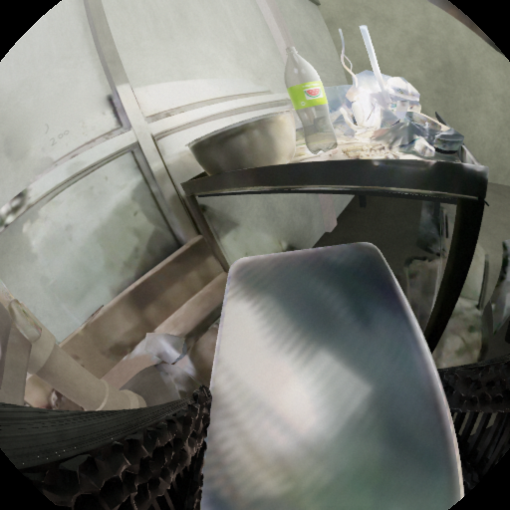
required lateral move for the small grey bag near (168, 349)	left
gripper advance to level with the small grey bag near (168, 349) (mm)	347
